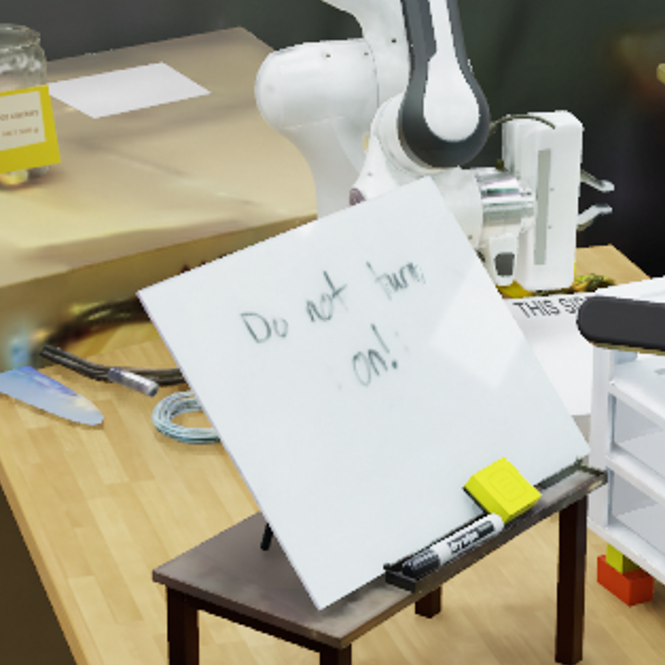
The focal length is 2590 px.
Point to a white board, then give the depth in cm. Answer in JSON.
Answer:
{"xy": [327, 433], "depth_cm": 218.2}

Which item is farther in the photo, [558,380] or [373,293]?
[558,380]

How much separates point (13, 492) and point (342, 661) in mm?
789

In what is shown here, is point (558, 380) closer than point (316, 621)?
No

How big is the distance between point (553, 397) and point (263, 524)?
309 millimetres

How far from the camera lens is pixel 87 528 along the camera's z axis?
8.887 ft

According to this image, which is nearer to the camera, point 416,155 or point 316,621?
point 316,621

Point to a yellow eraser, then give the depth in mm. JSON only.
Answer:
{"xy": [490, 488], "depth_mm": 2240}

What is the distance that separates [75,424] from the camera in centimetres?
295.8

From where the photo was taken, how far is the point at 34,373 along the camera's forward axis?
3.077 meters

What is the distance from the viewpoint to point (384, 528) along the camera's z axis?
7.134 feet

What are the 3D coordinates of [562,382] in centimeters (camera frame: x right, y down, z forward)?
(24.7, 5.4, 277.2)

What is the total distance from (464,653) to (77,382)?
2.605 ft

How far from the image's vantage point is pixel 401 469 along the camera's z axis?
221.8 cm

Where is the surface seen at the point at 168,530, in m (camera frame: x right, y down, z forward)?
(-0.170, 0.206, 2.702)

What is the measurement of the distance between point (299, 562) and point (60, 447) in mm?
848

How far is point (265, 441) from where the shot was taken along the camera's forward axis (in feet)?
6.999

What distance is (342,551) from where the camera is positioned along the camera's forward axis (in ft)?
6.997

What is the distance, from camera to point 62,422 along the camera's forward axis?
296.4cm

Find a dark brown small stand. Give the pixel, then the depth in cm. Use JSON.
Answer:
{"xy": [214, 583], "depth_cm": 216.2}
